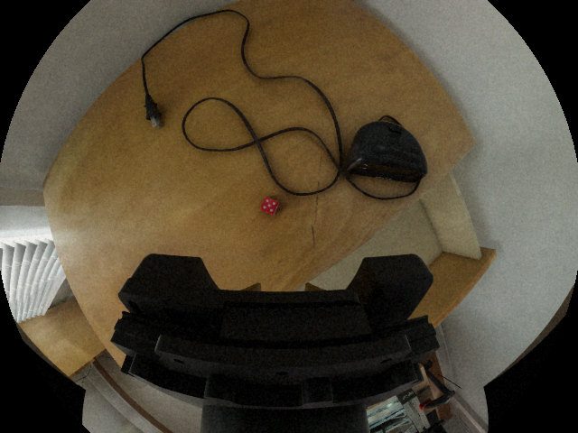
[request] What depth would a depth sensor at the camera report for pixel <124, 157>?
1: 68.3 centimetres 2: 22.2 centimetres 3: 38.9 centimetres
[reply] 2
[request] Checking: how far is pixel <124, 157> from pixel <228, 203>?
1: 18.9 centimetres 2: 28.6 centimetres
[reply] 1
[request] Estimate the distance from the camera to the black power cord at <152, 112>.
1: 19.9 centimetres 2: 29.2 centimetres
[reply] 1
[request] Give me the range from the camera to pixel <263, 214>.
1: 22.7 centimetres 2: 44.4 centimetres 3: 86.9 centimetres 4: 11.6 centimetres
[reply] 1
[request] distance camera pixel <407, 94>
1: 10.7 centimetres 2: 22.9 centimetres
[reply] 2
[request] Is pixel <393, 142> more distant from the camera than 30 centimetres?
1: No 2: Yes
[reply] 1
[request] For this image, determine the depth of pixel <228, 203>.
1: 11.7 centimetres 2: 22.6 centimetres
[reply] 2
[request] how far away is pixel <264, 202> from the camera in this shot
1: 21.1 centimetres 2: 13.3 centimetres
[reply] 1
